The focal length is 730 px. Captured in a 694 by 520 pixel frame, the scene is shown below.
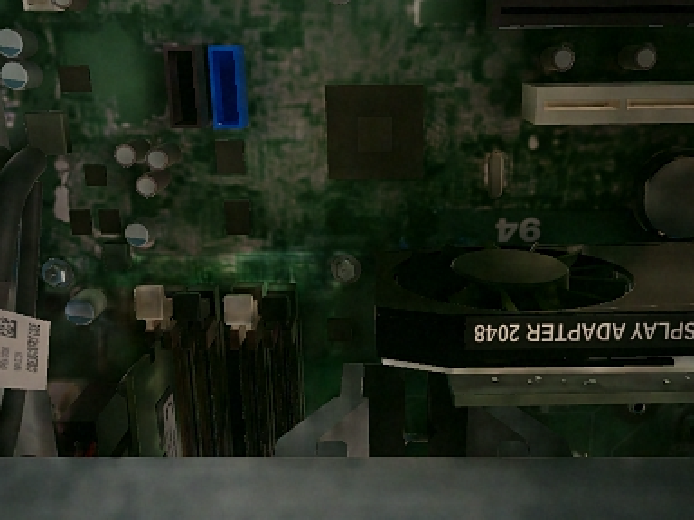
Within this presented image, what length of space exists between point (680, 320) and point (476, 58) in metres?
0.084

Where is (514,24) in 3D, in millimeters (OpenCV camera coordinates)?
(36, -51, 155)

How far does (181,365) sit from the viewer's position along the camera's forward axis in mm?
185

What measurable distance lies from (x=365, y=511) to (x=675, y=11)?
0.127 m

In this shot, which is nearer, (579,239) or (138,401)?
(138,401)

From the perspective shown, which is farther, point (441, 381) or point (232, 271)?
point (232, 271)

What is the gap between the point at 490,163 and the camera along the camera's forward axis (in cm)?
17.1

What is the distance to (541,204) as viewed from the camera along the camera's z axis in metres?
0.176

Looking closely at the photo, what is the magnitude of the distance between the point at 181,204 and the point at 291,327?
1.60 inches

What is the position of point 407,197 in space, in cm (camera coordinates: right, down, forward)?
(1.5, -1.5, 17.7)

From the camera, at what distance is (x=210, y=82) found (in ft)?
0.537

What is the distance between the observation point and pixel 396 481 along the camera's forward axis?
0.386 feet

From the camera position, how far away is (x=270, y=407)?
190mm

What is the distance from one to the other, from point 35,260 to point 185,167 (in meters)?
0.041

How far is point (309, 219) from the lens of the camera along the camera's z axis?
180 millimetres

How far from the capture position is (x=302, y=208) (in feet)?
0.588

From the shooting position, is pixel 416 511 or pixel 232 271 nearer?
pixel 416 511
